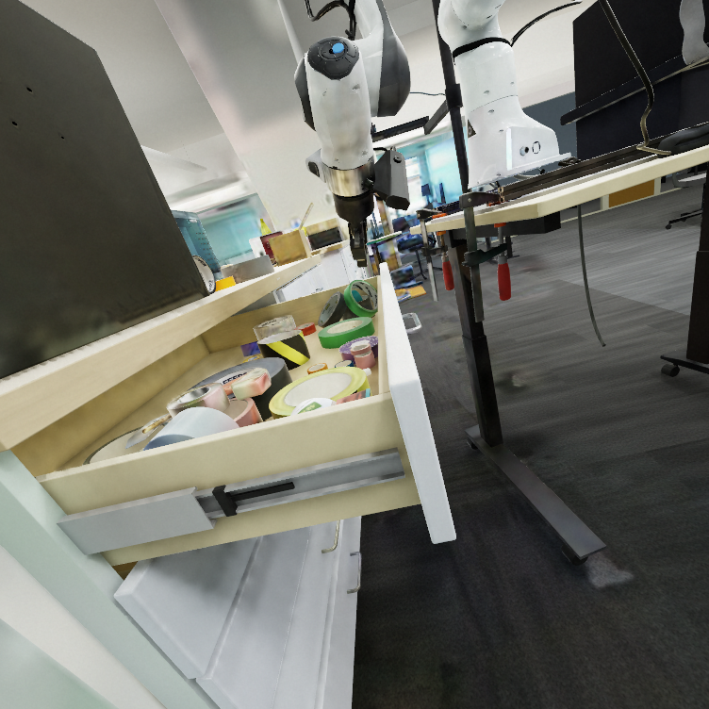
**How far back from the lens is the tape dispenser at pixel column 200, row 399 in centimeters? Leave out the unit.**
39.0

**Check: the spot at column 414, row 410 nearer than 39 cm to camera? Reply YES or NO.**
YES

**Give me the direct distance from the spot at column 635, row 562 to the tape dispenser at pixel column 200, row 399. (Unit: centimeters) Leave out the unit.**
107.0

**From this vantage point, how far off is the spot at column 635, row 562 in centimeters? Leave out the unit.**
76.8

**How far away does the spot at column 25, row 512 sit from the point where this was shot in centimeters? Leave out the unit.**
27.2

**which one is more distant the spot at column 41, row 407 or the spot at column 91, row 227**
spot at column 91, row 227

